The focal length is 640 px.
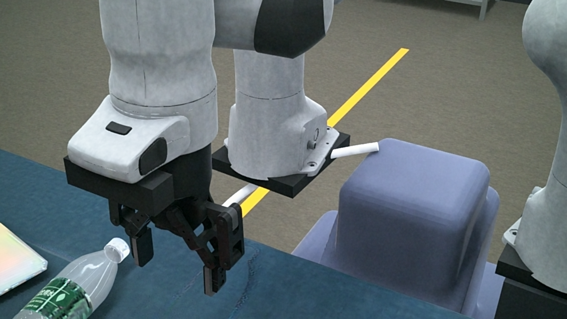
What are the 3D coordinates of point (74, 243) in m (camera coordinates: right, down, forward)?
(-0.305, 0.122, 0.931)

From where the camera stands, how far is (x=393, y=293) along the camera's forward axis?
852 mm

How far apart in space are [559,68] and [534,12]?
0.068 metres

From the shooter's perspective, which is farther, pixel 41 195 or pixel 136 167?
pixel 41 195

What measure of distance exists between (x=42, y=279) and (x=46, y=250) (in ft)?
0.203

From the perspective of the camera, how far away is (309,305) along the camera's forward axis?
0.830m

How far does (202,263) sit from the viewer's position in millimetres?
897

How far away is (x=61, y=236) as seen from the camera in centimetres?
94.4

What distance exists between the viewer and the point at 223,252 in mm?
573

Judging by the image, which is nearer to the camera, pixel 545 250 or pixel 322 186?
pixel 545 250

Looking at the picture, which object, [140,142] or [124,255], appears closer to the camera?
[140,142]

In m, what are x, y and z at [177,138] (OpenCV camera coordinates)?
(-0.084, -0.016, 0.506)

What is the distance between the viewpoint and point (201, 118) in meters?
0.518

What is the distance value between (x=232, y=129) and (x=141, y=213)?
49.2 cm

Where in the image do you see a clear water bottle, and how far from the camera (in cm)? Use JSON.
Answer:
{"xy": [73, 294], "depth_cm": 75.9}

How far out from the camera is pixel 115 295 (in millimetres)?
841

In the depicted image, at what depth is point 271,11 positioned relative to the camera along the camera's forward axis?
1.722 feet

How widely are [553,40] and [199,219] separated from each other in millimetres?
425
